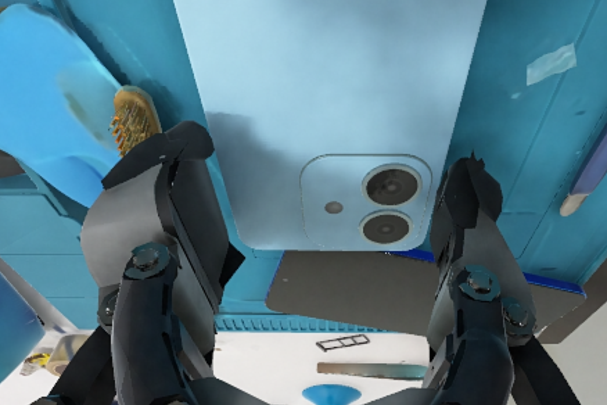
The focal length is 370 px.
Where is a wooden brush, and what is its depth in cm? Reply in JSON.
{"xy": [136, 100], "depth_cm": 11.7}
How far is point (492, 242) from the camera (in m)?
0.099
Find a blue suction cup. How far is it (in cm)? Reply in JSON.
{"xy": [329, 400], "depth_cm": 33.3}
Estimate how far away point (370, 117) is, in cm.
11.1
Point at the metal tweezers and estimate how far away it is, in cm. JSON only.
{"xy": [380, 371], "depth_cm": 29.2}
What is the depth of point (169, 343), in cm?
6.8
